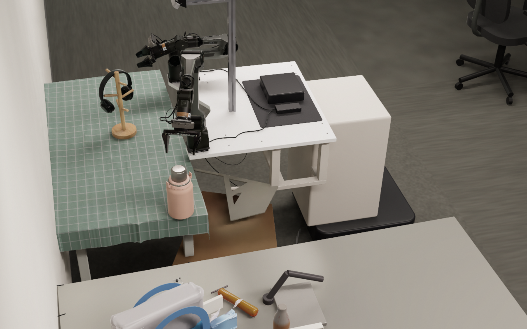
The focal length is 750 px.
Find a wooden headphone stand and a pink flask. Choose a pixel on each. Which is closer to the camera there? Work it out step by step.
Wooden headphone stand: pixel (117, 131), depth ≈ 347.7 cm
Pink flask: pixel (178, 198), depth ≈ 294.5 cm
Depths: 294.5 < 347.7
Closer: pink flask
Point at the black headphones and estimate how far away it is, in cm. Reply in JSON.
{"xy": [107, 108], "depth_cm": 338.1}
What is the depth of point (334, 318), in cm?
255.1
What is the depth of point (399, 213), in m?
4.00
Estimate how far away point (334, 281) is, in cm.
269.3
